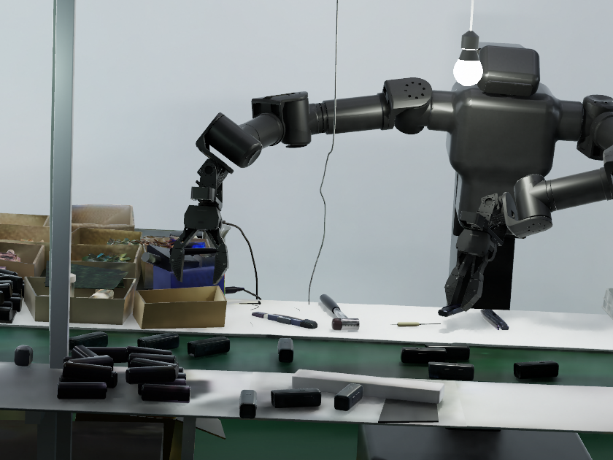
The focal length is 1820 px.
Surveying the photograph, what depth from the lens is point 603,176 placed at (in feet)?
13.778

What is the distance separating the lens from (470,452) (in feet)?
15.271

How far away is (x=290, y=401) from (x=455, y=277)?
0.849 m

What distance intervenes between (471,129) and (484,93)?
0.094 m

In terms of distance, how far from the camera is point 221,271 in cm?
416.2

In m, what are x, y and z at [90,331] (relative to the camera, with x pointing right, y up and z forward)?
(-0.485, -0.228, 4.084)

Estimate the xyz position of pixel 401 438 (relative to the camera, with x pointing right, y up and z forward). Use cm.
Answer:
(24.8, -54.4, 474.1)

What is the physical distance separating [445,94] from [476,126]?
4.49 inches

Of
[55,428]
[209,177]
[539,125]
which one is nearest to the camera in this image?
[55,428]

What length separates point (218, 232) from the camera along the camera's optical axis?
4.177 m

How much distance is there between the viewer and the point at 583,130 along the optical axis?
4488 millimetres

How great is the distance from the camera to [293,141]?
14.430 ft

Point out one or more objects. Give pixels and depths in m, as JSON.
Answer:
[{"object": "green circuit board panel", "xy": [111, 277], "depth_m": 4.237}, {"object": "black rectangular block", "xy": [553, 366], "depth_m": 3.877}, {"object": "open brown box", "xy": [154, 303], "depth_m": 4.082}]

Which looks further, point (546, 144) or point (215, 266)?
point (546, 144)

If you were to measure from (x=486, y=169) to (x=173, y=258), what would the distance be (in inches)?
33.03

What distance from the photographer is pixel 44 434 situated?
3787mm

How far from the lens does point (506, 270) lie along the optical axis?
187.04 inches
